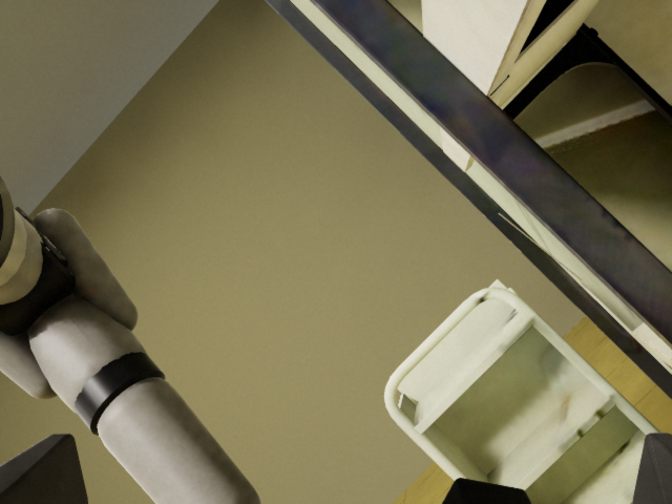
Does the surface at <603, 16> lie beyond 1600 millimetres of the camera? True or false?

false

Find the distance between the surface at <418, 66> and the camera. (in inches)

18.1 inches

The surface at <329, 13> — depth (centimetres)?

46.7 centimetres

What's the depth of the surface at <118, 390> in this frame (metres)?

0.552 metres

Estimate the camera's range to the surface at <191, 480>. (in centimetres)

52.4 centimetres

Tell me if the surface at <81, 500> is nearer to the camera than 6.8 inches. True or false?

true

